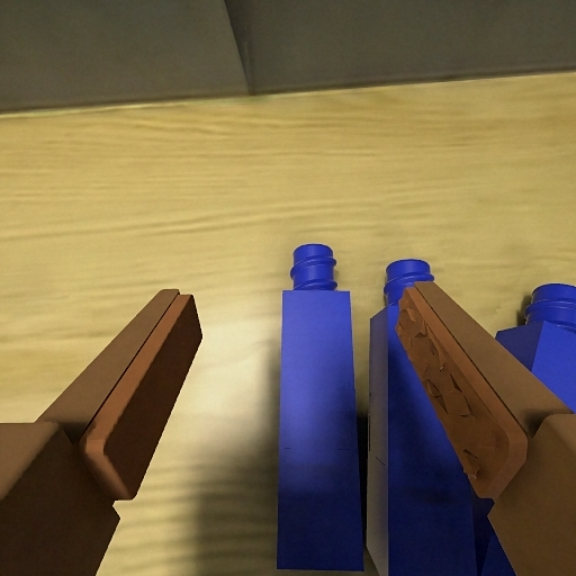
In this picture, how far from the camera is the blue table leg @ 327,375? Tell me briefly.
Depth: 11.7 centimeters.
What's the camera's distance to the spot at 394,89? Tell me briefly.
Roughly 20.1 centimeters from the viewpoint.
what is distance of the spot at 333,232 to the camera
Tell me briefly.
Looks like 16.9 centimeters.
